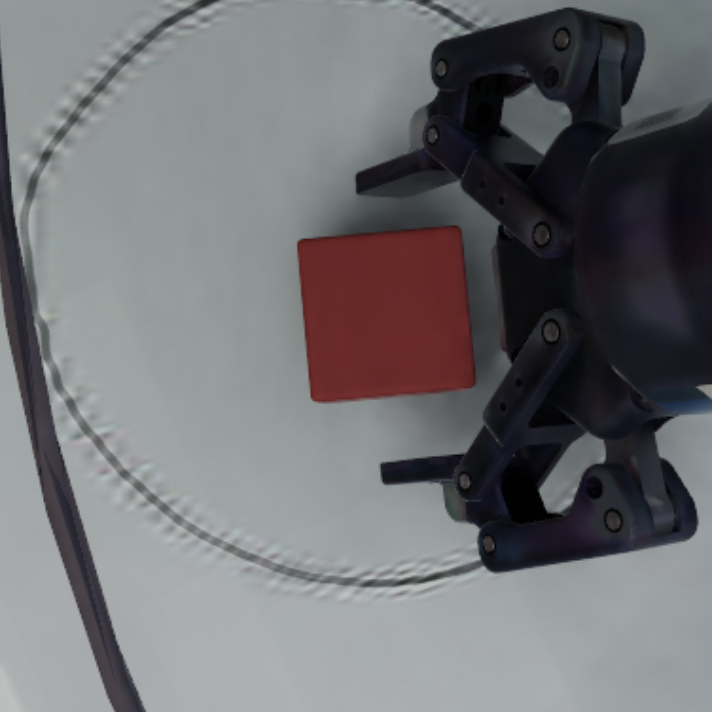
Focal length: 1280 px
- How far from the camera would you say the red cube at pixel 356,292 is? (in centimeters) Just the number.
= 38.9
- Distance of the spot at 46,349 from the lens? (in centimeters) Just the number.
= 44.3
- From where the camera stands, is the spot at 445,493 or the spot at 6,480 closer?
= spot at 445,493
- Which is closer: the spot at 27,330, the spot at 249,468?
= spot at 27,330
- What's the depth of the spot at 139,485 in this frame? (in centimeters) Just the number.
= 43.9
